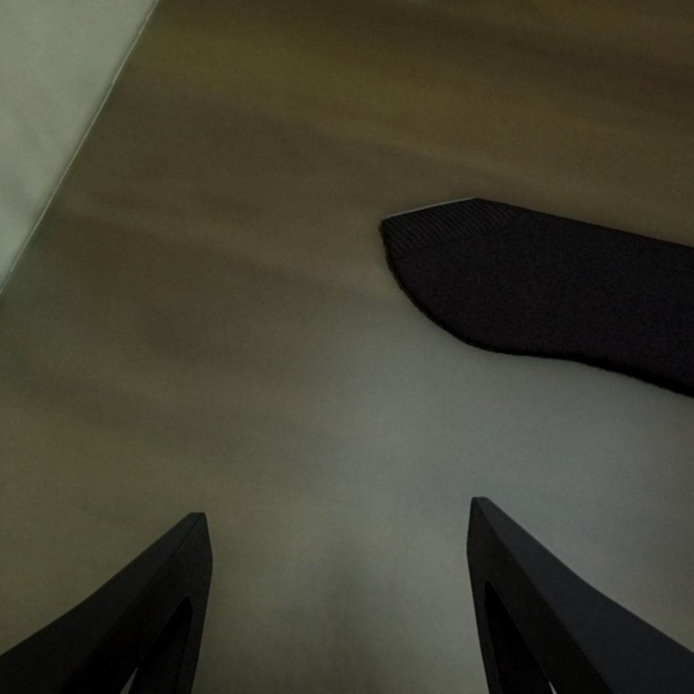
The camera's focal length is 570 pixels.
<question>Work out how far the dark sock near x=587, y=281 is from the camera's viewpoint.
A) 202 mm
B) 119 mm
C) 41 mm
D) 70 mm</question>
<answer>A) 202 mm</answer>
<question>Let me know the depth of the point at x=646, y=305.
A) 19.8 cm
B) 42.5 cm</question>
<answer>A) 19.8 cm</answer>
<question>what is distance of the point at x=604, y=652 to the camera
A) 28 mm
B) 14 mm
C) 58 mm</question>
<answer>C) 58 mm</answer>
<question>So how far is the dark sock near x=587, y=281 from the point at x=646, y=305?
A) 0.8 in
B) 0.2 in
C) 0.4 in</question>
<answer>A) 0.8 in</answer>
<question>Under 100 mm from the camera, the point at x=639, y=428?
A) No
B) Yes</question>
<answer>A) No</answer>
